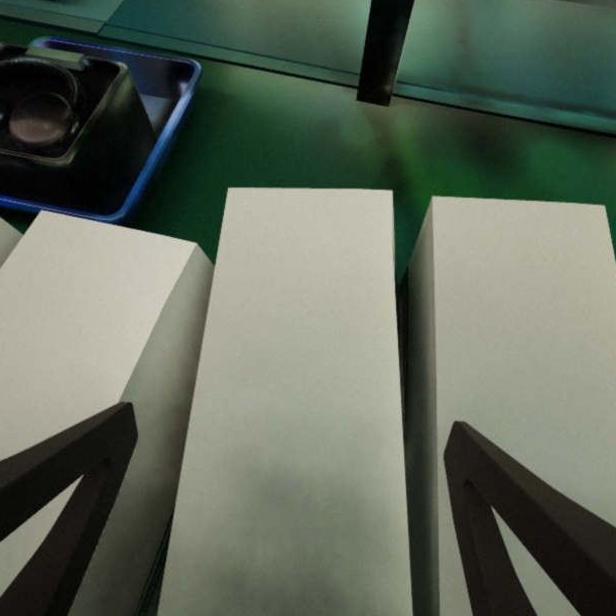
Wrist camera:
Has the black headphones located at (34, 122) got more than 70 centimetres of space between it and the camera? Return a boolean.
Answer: false
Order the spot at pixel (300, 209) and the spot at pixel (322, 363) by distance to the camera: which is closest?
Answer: the spot at pixel (322, 363)
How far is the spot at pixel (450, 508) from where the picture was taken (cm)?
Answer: ~14.0 centimetres
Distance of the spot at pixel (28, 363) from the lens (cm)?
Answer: ~16.1 centimetres
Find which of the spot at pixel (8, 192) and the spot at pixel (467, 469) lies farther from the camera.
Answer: the spot at pixel (8, 192)
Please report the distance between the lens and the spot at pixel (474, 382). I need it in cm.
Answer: ~15.9 centimetres
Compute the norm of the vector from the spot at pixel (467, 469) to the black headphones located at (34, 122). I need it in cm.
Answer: ~56.0 centimetres
